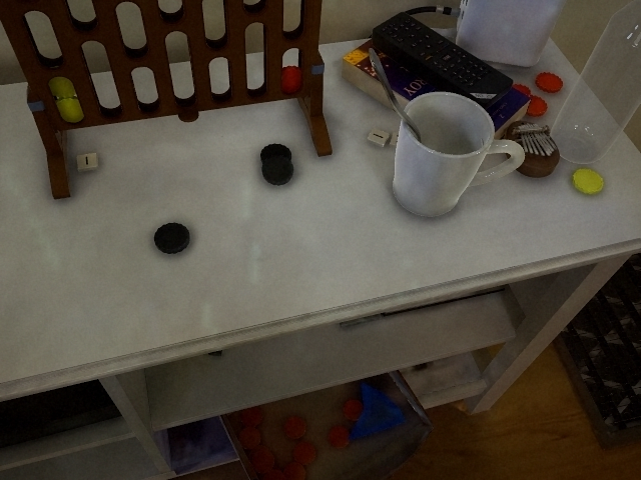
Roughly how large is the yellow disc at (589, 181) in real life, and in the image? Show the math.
True span ≈ 3.3 cm
Edges: (571, 177), (602, 184)
Apparent span = sqrt((602 - 571)^2 + (184 - 177)^2) = 32 px
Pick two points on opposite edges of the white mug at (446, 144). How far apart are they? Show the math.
True span ≈ 10.5 cm
Edges: (393, 178), (490, 117)
Apparent span = sqrt((490 - 393)^2 + (178 - 117)^2) = 115 px
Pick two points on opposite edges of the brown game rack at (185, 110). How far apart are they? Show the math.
True span ≈ 27.1 cm
Edges: (27, 100), (323, 80)
Apparent span = sqrt((323 - 27)^2 + (100 - 80)^2) = 297 px
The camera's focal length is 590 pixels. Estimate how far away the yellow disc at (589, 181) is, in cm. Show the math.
Depth = focal length * true span / apparent span = 590 * 3.3 / 32 = 60.8 cm
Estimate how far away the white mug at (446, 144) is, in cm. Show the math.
Depth = focal length * true span / apparent span = 590 * 10.5 / 115 = 53.9 cm
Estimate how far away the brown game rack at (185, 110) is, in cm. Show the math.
Depth = focal length * true span / apparent span = 590 * 27.1 / 297 = 53.8 cm
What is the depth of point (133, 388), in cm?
67.1
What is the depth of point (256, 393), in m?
0.80
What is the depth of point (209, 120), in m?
0.64
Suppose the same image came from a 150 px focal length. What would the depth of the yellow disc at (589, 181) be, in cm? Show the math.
Depth = focal length * true span / apparent span = 150 * 3.3 / 32 = 15.5 cm
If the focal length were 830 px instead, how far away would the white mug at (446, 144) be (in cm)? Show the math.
Depth = focal length * true span / apparent span = 830 * 10.5 / 115 = 75.8 cm
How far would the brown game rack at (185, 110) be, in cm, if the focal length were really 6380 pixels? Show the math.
Depth = focal length * true span / apparent span = 6380 * 27.1 / 297 = 582.1 cm
